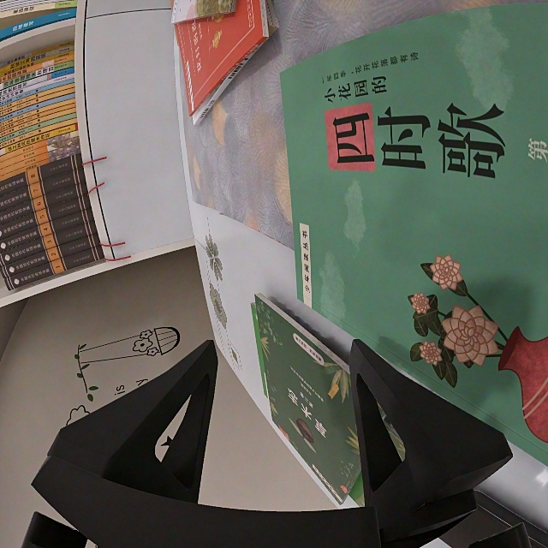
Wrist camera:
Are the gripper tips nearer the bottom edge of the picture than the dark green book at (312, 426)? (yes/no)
no

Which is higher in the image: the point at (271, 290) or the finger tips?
the point at (271, 290)

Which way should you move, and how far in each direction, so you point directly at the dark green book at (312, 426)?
right 3.4 cm, down 17.1 cm

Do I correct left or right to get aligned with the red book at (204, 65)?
left

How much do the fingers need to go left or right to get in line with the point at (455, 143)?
right 6.2 cm

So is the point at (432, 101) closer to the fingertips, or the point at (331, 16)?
the point at (432, 101)

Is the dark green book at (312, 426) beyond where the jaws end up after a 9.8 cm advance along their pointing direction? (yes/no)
no

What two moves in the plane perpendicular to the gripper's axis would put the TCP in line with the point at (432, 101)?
right 5.5 cm, up 10.5 cm

